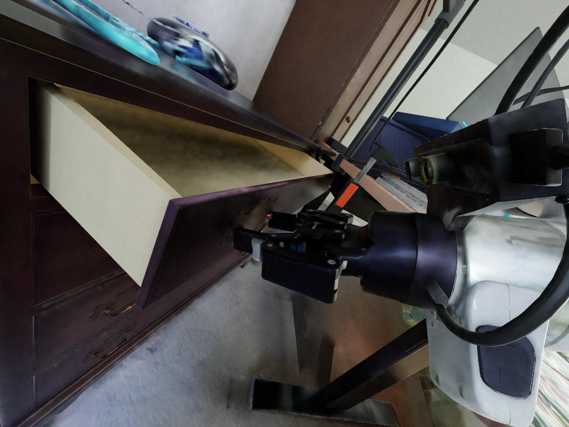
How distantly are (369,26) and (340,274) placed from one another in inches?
41.90

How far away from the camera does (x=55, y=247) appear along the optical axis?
0.670 feet

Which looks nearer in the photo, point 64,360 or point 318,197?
point 64,360

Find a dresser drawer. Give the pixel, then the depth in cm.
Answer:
[61,331], 28.5 cm

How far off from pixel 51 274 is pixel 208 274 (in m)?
0.504

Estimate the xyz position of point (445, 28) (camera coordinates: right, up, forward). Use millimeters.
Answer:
(451, 518, 531)

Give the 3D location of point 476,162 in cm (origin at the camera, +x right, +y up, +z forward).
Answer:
(8.7, 2.3, 8.6)

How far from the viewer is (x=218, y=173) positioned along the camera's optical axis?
38.0 cm

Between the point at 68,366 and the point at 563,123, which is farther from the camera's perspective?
the point at 68,366

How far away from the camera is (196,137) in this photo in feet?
1.617

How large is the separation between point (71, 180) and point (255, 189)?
5.76 inches

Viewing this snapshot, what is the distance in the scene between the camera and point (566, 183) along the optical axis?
70 mm

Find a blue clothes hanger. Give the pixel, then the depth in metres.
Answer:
[124,40], 0.130 metres

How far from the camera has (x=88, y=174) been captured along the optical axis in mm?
142

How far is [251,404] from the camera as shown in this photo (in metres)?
0.599

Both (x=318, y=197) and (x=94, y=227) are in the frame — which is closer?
(x=94, y=227)

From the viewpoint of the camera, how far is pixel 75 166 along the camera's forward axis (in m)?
0.146

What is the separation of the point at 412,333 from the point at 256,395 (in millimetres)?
470

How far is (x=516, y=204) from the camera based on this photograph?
0.087m
